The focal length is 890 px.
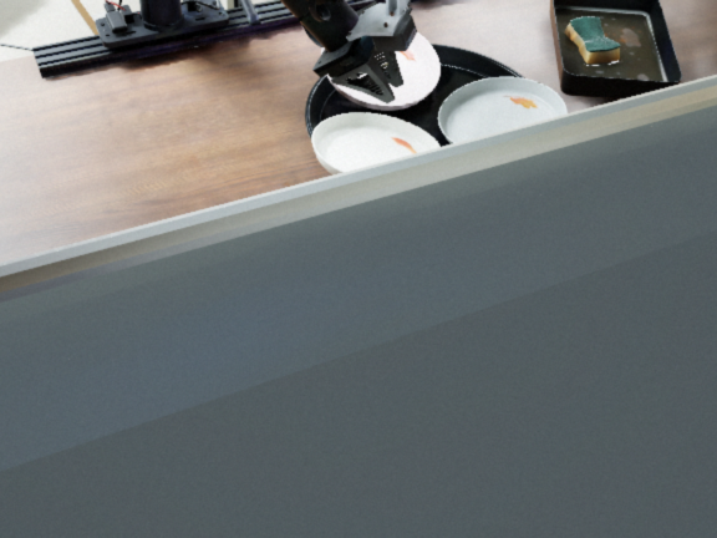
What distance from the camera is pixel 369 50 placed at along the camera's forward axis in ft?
3.519

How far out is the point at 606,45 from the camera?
4.634 ft

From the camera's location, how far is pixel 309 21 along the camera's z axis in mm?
1059

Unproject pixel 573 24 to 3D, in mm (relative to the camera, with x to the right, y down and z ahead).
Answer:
(353, -402, 1450)

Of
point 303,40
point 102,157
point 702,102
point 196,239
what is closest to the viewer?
point 196,239

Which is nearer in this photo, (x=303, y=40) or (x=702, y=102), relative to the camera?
(x=702, y=102)

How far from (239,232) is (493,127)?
73.0cm

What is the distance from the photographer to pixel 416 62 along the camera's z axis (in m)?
1.385

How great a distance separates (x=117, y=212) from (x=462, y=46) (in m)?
0.637

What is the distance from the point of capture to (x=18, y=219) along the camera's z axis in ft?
3.766

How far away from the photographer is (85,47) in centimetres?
138.4

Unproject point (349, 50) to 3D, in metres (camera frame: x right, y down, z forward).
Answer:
(-0.011, -0.259, 1.050)

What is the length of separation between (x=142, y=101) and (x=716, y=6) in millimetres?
1013

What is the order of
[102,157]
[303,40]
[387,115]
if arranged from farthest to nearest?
[303,40], [387,115], [102,157]

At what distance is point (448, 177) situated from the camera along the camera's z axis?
27.07 inches

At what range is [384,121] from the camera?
4.217 feet

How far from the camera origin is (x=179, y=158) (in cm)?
124.0

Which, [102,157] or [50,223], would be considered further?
[102,157]

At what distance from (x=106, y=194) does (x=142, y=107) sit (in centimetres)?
19.1

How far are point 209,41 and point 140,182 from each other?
338 millimetres

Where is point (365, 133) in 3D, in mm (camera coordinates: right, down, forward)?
(10, -194, 1272)

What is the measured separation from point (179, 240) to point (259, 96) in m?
0.756
